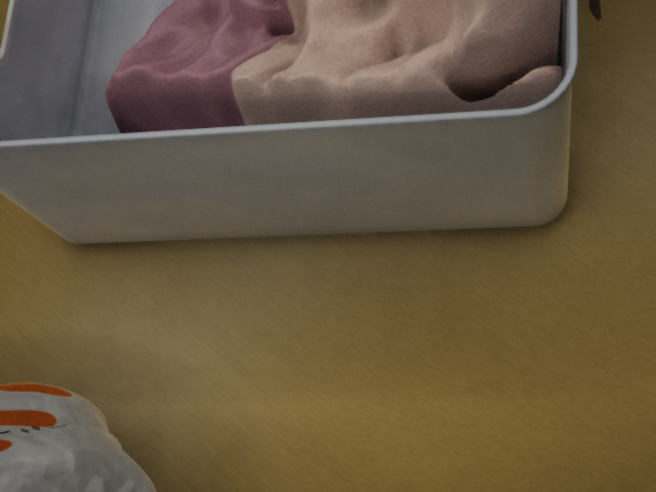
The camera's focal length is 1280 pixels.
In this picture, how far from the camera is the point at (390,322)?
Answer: 81.1cm.
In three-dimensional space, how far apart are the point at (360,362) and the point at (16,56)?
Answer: 31.1cm.
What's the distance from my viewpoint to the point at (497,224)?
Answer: 80.8cm.
